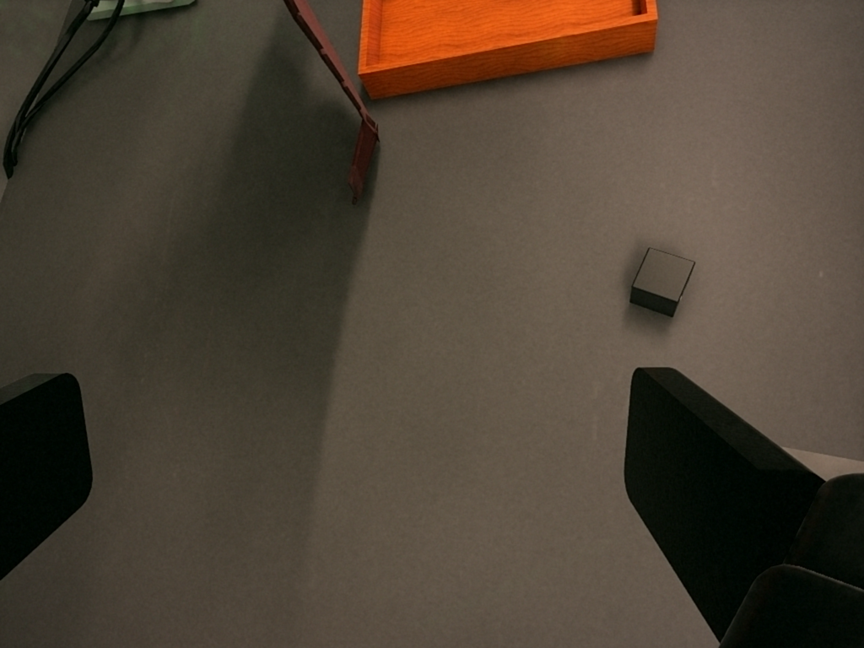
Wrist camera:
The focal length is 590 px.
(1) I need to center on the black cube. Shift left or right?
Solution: right
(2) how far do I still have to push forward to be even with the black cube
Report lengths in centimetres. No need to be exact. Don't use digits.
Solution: thirty-four centimetres
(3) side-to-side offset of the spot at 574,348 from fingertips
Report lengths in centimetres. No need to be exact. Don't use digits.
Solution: right by thirteen centimetres
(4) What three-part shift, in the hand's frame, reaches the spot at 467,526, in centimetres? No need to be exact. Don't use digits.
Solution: right by four centimetres; down by twenty-three centimetres; forward by thirty-two centimetres
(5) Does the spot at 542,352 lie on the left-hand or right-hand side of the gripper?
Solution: right
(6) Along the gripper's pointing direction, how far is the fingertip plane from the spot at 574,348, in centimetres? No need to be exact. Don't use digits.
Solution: thirty-seven centimetres
